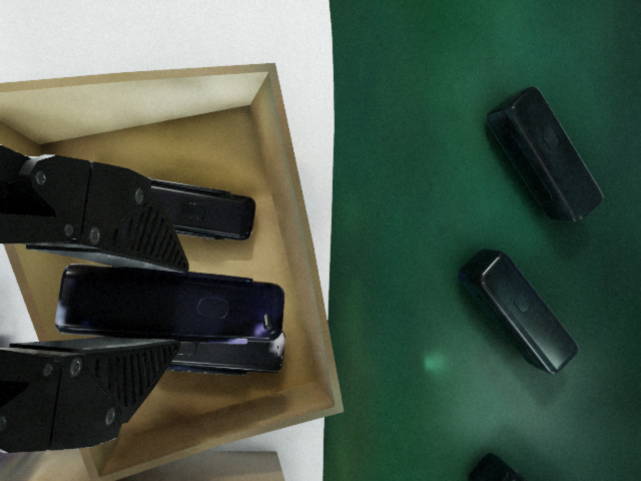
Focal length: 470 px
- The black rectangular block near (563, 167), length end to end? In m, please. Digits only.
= 0.099
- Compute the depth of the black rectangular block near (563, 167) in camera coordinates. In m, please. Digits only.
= 0.319
